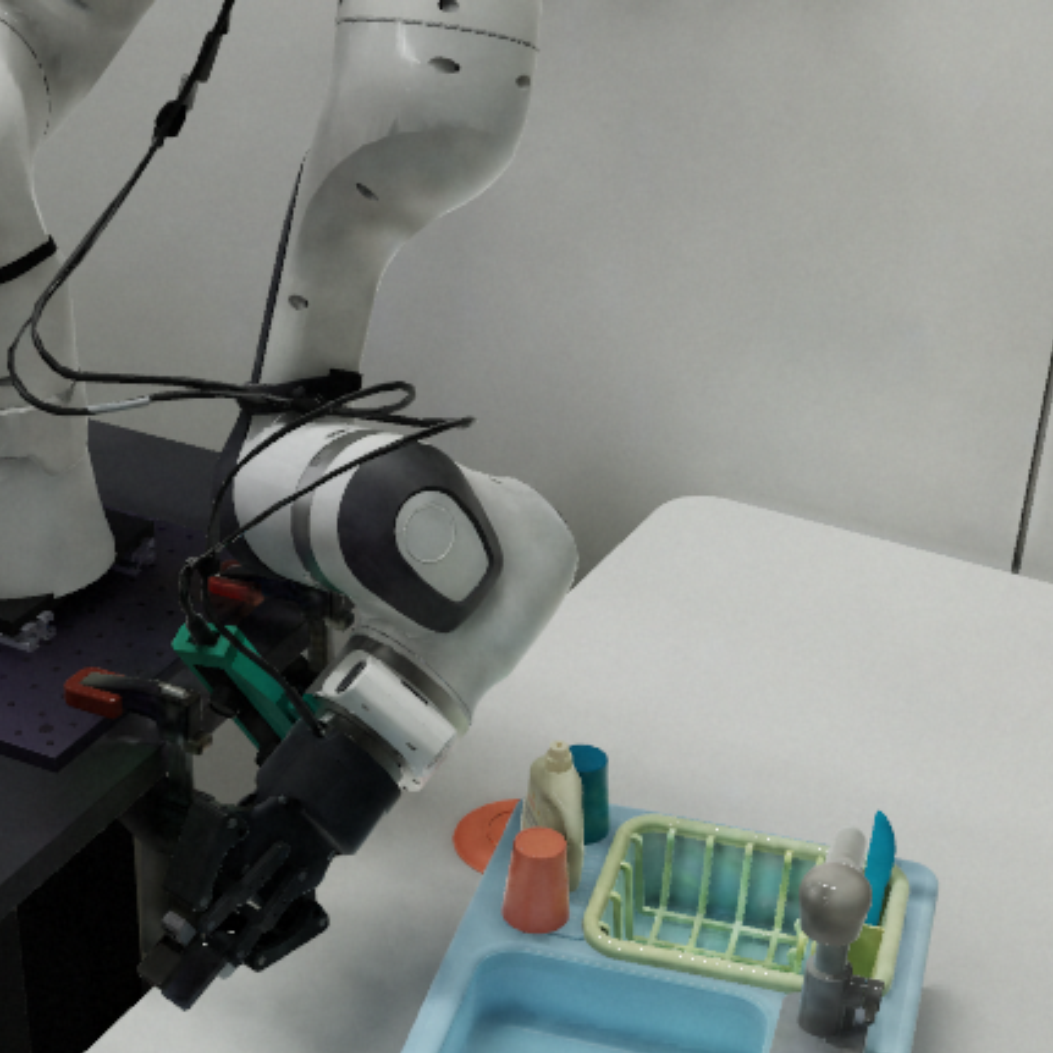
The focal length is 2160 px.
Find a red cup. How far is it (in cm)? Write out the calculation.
Position in the image: (546, 863)
Edges: (535, 828), (535, 932)
Size in the image = 932 - 828 = 104 px
Physical size ≈ 6.2 cm
Distance = focal length × physical size / size in the image = 2160 × 6.2 / 104 = 128.8 cm
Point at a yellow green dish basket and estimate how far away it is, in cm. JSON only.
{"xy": [594, 936], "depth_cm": 127.7}
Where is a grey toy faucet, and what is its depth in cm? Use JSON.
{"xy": [836, 1042], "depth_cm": 119.4}
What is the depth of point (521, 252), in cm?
196.2
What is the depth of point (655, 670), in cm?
172.8
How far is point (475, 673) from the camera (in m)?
1.240
